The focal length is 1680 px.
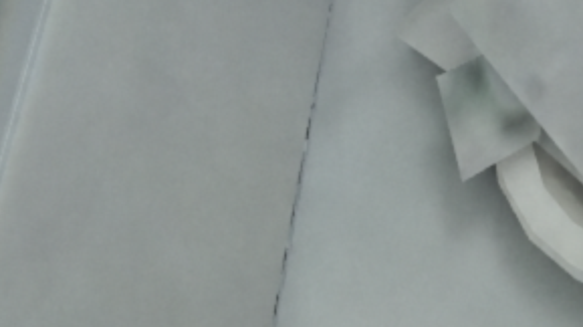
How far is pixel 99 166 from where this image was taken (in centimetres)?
41.4

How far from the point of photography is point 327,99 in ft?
1.615

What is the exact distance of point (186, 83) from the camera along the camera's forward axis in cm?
44.8

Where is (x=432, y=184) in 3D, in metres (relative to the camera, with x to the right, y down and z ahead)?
(0.038, 0.006, 0.449)

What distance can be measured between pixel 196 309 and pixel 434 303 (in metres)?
0.061

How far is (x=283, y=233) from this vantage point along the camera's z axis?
0.470 m

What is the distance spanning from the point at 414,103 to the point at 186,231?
0.078 meters

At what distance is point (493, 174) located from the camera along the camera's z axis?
438 mm

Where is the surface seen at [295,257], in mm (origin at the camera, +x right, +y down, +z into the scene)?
(1, 26, 467)

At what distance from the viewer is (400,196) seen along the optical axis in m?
0.454

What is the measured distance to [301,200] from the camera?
47.7 centimetres

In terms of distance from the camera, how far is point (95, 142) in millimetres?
414

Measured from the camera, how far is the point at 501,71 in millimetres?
408

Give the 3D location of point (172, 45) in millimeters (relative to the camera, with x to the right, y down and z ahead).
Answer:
(-31, -31, 446)
